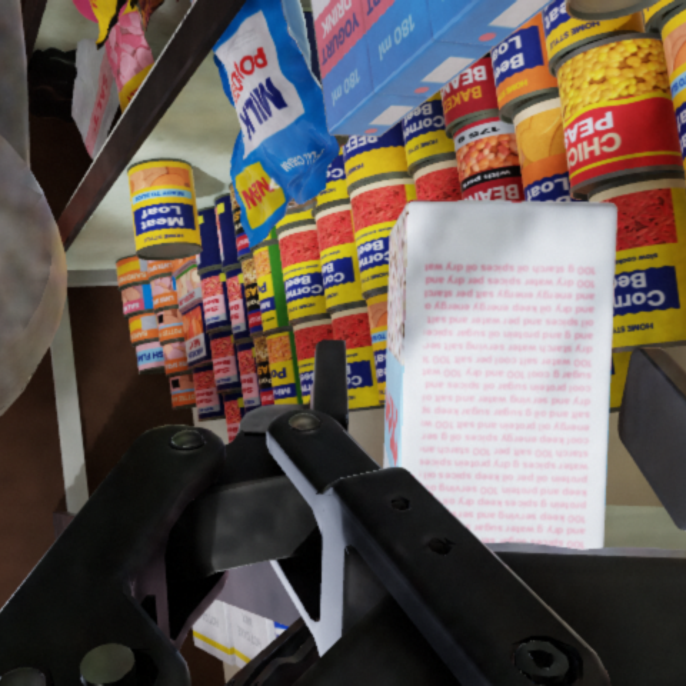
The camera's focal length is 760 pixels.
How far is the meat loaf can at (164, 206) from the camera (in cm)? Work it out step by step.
Real size ~ 10.7 cm
Endpoints: (159, 158), (170, 260)
Apparent size = sqrt((170 - 159)**2 + (260 - 158)**2) = 103 px
Distance from the camera = focal length * real size / apparent size = 760 * 10.7 / 103 = 79.0 cm
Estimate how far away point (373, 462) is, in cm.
11.0
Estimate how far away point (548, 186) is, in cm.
45.7
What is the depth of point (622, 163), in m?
0.396
